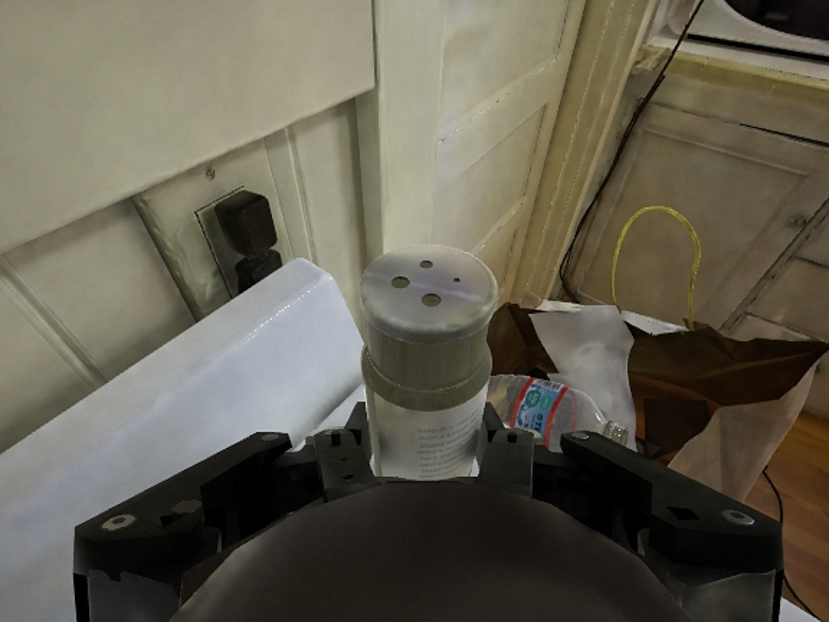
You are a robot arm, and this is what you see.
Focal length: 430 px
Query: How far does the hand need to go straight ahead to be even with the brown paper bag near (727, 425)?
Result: 20.8cm.
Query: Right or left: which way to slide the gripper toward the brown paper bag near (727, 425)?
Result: Right.
